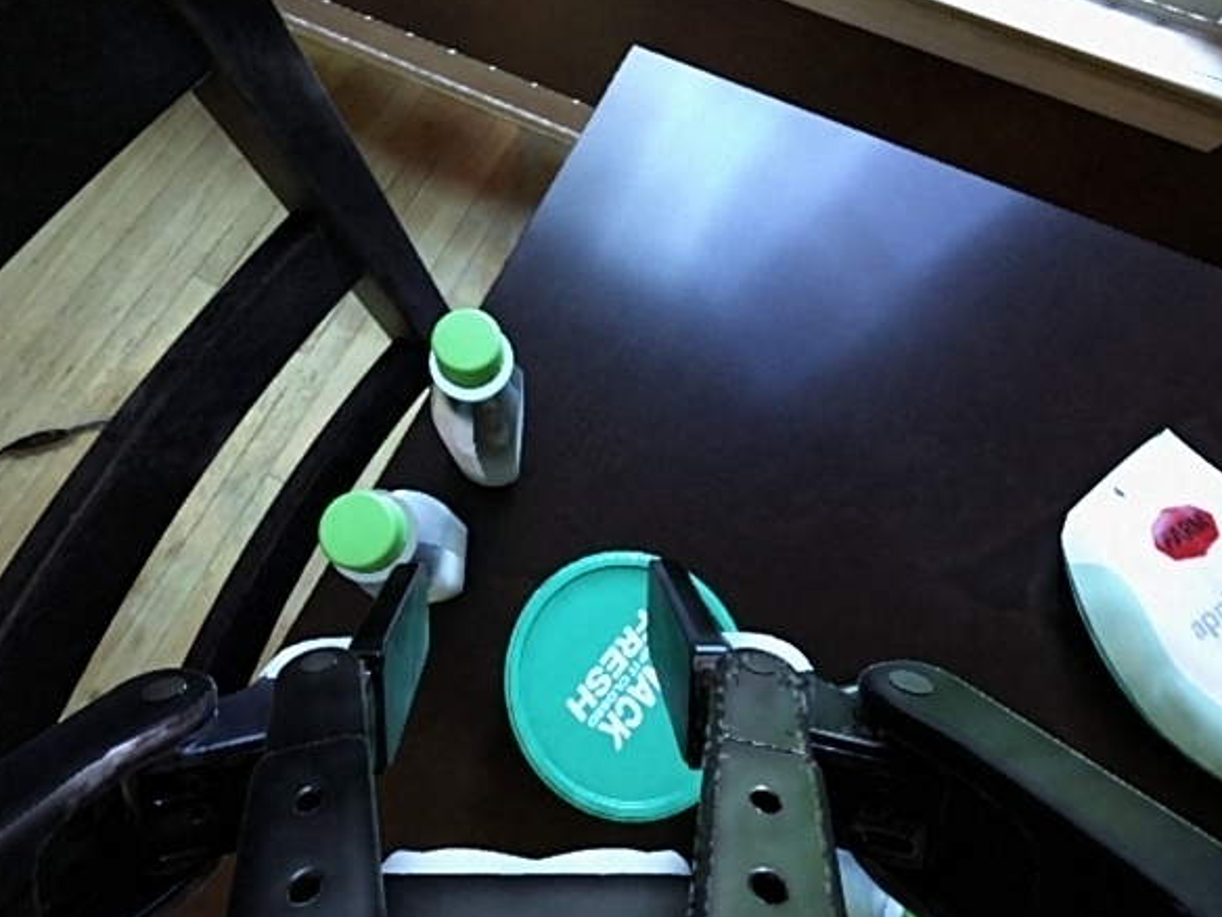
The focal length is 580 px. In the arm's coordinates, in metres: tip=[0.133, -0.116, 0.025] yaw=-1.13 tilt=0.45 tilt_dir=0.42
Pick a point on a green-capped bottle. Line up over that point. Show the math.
Green-capped bottle: pixel (467, 407)
Spot straight below the gripper: (535, 595)
Offset right in the picture ≈ -0.027 m
Offset up in the picture ≈ 0.074 m
Picture right, in the arm's axes = (cos(yaw), sin(yaw)) = (cos(-1.13), sin(-1.13)) = (0.427, -0.904)
Picture up, in the arm's axes = (-sin(yaw), cos(yaw)) = (0.904, 0.427)
Move = offset right × picture right + offset up × picture up = -0.027 × (0.427, -0.904) + 0.074 × (0.904, 0.427) = (0.055, 0.056) m
Target = tip + move = (0.133, -0.116) + (0.055, 0.056) = (0.188, -0.060) m
Length of the move = √(0.055² + 0.056²) = 0.078 m
Already lined up (within 0.02 m)? 0.078 ≥ 0.02, so no
